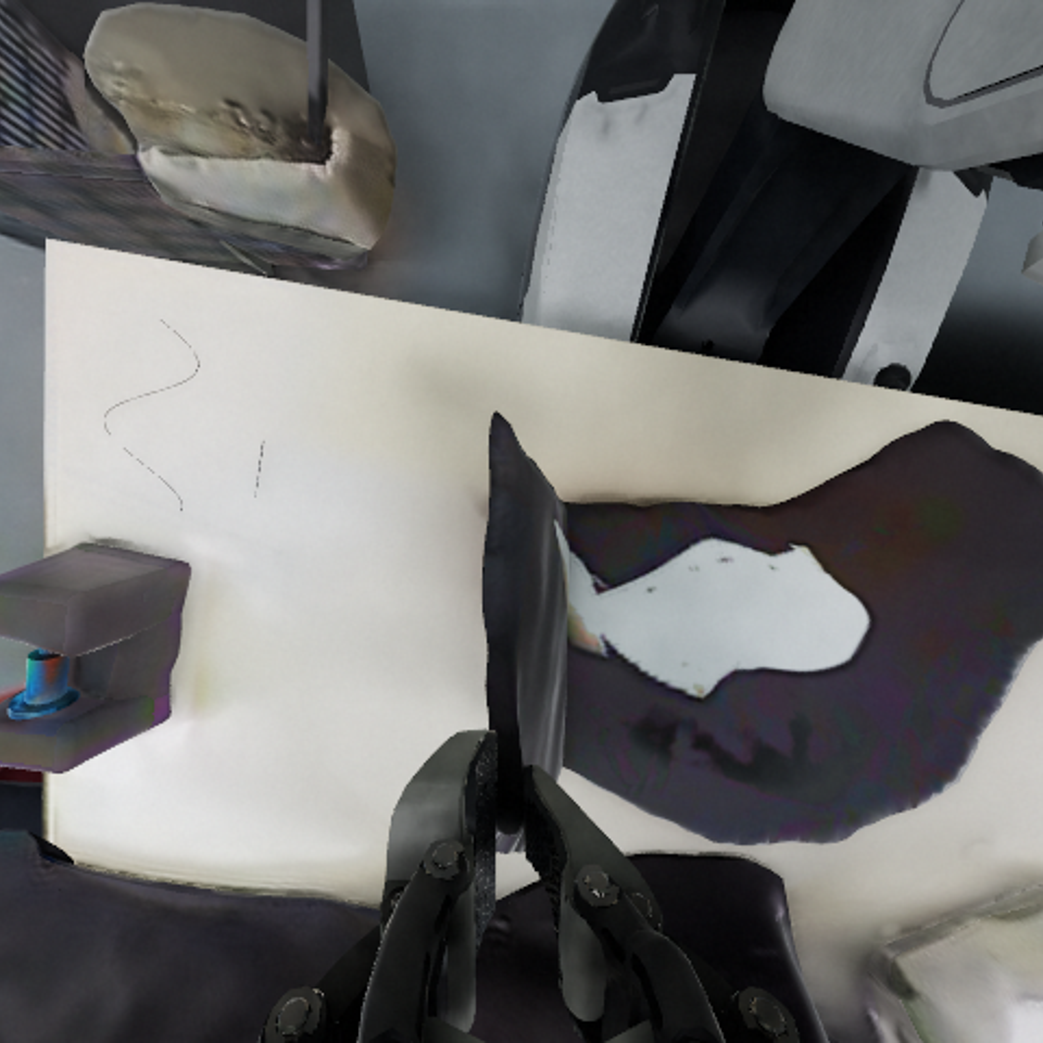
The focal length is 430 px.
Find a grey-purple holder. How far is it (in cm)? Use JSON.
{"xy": [64, 715], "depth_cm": 25.2}
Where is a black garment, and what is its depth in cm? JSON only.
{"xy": [652, 665], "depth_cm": 29.6}
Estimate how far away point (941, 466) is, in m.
0.285
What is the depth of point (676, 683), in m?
0.300
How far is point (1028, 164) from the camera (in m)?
0.233
